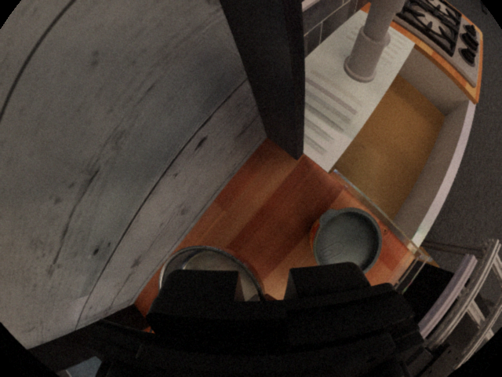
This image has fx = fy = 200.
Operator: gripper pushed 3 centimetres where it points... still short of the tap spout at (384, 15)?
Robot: Yes.
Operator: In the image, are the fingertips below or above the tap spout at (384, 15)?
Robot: The fingertips appear below the tap spout at (384, 15) in the image.
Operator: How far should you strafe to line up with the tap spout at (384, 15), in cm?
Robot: It comes to 12.3 centimetres right.
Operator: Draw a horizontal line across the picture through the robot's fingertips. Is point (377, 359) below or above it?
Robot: In the picture, point (377, 359) is below the robot's fingertips.
